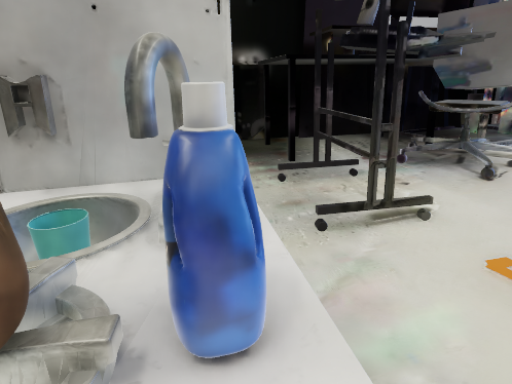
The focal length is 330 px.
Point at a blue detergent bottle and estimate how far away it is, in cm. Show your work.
Pixel: (233, 299)
Edges: (206, 131), (222, 356)
Size in the image = √((222 − 206)² + (356 − 131)²) = 226 px
Real size ≈ 10.3 cm
Distance from the camera = focal length × real size / size in the image = 330 × 10.3 / 226 = 15.0 cm
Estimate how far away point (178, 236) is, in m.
0.135
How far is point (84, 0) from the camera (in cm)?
37.6
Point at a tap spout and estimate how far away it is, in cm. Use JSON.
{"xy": [147, 50], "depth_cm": 23.0}
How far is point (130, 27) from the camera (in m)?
0.394
